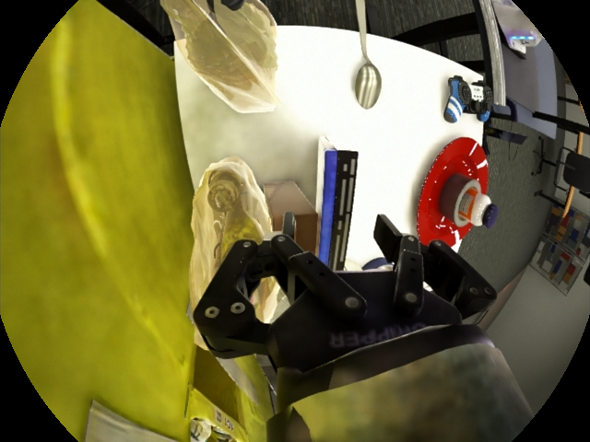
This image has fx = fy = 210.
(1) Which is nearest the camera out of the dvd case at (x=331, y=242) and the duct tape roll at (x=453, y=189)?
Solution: dvd case
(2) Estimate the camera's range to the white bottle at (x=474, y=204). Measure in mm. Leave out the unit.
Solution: 295
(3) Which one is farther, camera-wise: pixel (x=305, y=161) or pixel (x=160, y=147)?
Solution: pixel (x=305, y=161)
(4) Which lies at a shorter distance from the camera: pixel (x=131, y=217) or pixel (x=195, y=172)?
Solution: pixel (x=131, y=217)
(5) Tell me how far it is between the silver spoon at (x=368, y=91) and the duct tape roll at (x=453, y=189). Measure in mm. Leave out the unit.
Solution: 251
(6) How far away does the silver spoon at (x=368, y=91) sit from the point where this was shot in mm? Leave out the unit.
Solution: 240
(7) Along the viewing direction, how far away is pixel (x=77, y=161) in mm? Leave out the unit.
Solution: 79
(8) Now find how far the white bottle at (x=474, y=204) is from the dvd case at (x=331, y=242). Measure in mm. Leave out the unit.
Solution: 342
